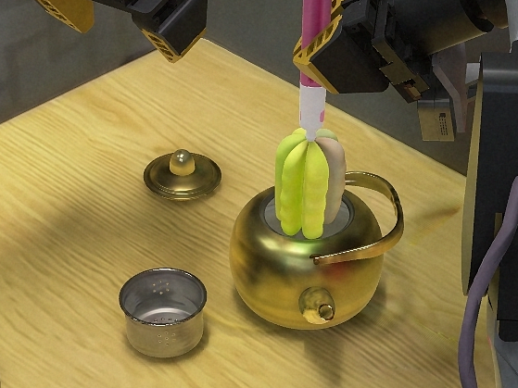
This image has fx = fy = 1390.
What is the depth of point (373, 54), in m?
0.95
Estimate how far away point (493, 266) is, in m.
0.67
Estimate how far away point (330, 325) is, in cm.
117.0
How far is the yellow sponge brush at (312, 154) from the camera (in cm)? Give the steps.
True size ≈ 5.3 cm
Edges: (276, 154), (344, 154)
Size in the image = 344 − 276 = 68 px
Depth = focal length × true size / size in the image = 1390 × 5.3 / 68 = 108.3 cm
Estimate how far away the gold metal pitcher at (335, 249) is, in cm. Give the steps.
True size ≈ 14.5 cm
Edges: (230, 269), (401, 237)
Size in the image = √((401 − 230)² + (269 − 237)²) = 174 px
Depth = focal length × true size / size in the image = 1390 × 14.5 / 174 = 115.8 cm
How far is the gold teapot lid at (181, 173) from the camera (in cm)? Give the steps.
True size ≈ 5.0 cm
Edges: (173, 152), (191, 199)
Size in the image = √((191 − 173)² + (199 − 152)²) = 50 px
Depth = focal length × true size / size in the image = 1390 × 5.0 / 50 = 139.0 cm
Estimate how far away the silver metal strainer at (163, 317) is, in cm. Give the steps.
True size ≈ 7.9 cm
Edges: (163, 267), (163, 357)
Size in the image = 357 − 267 = 90 px
Depth = focal length × true size / size in the image = 1390 × 7.9 / 90 = 122.0 cm
